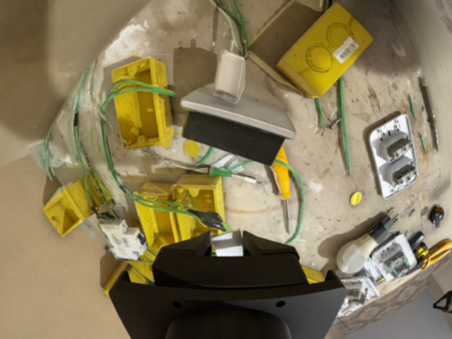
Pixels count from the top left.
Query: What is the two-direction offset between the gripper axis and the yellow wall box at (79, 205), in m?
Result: Aligning the claw with the yellow wall box at (79, 205) in the tool frame takes 0.222 metres left and 0.012 metres down.
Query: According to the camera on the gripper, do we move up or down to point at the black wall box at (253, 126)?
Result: Up, in the camera frame.
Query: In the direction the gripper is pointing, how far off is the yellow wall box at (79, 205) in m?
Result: 0.079 metres forward.
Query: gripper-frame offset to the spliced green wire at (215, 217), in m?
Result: Using the gripper's own axes, the move from the fingertips to the spliced green wire at (215, 217) is 0.014 metres left, 0.010 metres down and 0.062 metres forward.
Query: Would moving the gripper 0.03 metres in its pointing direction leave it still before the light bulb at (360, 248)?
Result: yes
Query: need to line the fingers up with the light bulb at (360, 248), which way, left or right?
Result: My answer: right.
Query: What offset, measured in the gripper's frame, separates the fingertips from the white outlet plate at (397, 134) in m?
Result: 0.242 metres right, 0.097 metres up and 0.067 metres forward to reach the white outlet plate at (397, 134).
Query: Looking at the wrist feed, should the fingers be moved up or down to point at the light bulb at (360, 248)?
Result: That's a move down.
